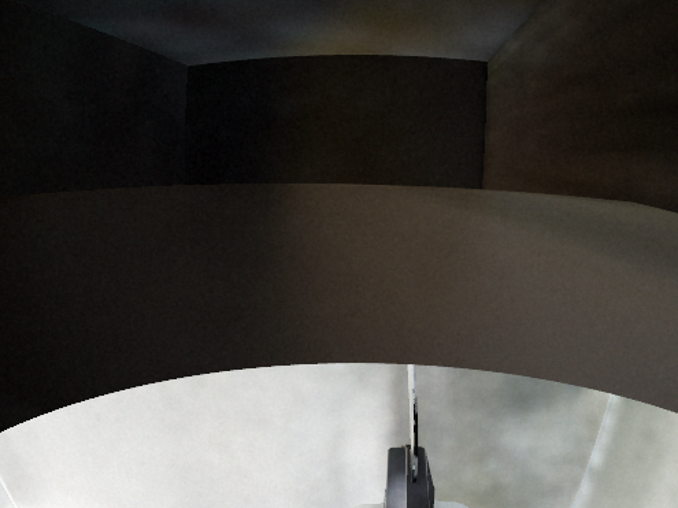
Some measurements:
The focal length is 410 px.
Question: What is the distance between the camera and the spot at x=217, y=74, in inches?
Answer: 28

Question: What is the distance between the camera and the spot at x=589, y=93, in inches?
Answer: 10

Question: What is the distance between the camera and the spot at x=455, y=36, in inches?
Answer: 20

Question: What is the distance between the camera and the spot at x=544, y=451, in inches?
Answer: 6

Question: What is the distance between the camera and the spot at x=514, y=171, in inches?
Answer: 19

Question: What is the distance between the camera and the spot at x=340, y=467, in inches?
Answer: 7

